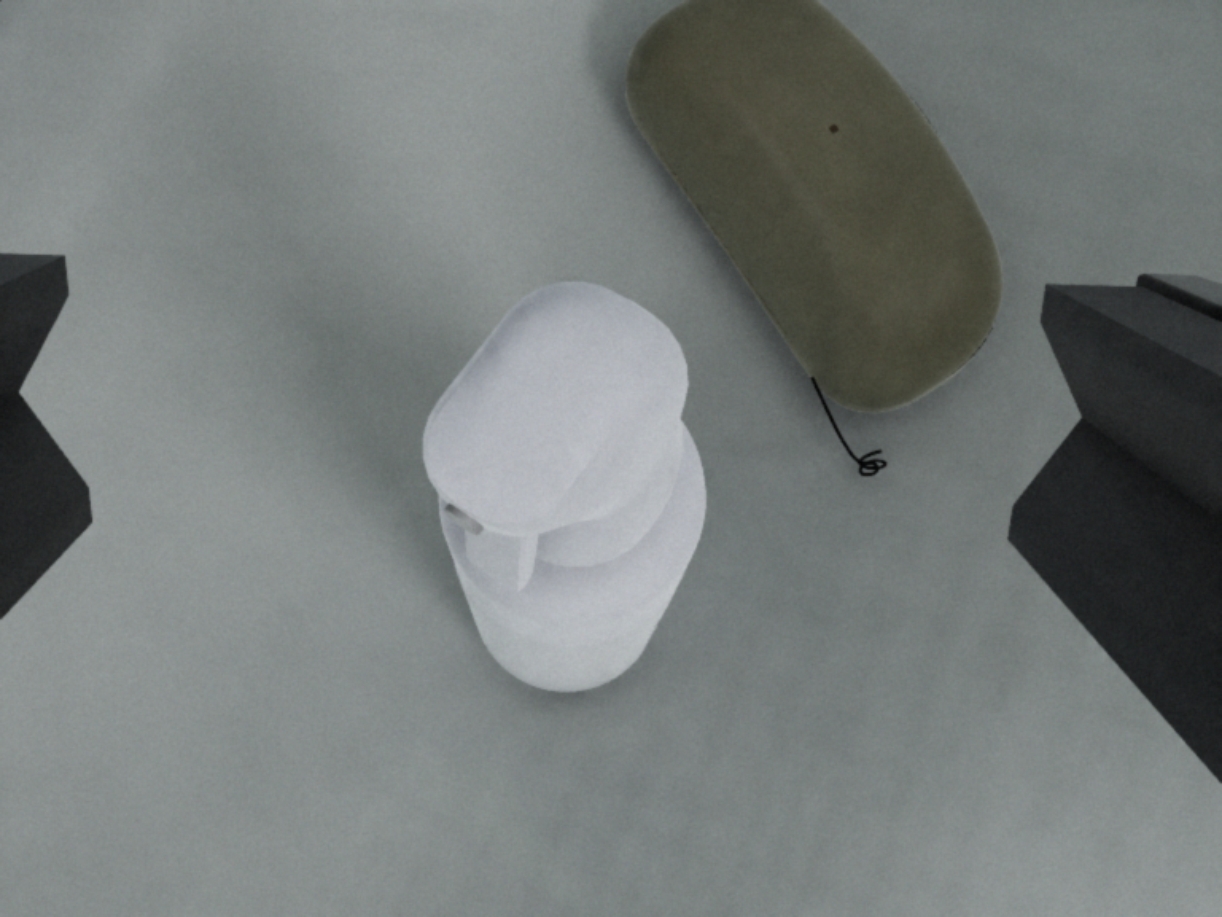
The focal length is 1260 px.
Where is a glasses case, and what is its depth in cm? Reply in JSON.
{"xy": [896, 323], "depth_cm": 40.7}
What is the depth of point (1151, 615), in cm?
8.0
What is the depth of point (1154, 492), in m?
0.086
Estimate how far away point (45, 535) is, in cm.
9.0
